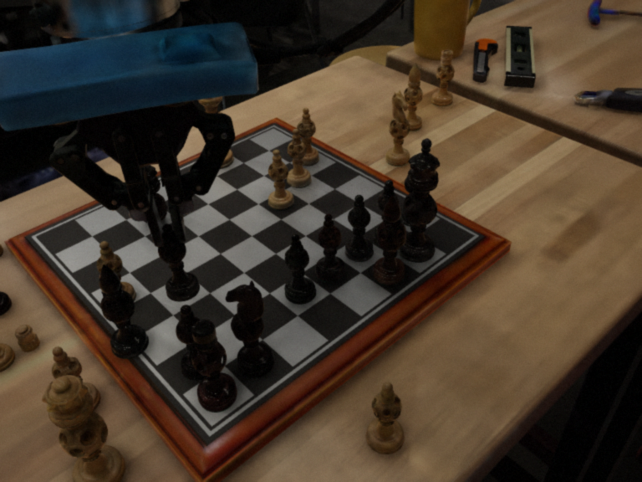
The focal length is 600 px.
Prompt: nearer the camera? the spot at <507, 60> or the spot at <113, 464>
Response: spot at <113, 464>

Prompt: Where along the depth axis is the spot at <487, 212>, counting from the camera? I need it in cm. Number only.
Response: 66.5

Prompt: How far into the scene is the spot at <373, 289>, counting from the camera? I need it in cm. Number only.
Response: 54.9

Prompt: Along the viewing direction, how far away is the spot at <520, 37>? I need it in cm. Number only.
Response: 99.6

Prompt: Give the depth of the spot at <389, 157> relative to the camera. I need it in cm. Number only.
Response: 74.2

